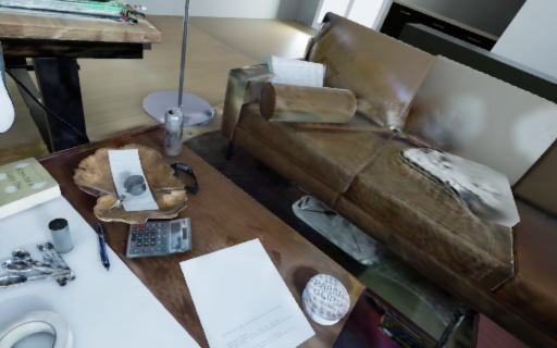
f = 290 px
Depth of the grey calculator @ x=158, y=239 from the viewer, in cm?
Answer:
Roughly 69.3 centimetres.
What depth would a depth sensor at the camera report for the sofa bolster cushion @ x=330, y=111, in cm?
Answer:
Roughly 136.5 centimetres.
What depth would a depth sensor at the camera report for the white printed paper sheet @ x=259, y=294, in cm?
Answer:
Roughly 67.3 centimetres.
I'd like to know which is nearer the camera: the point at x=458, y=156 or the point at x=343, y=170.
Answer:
The point at x=343, y=170.
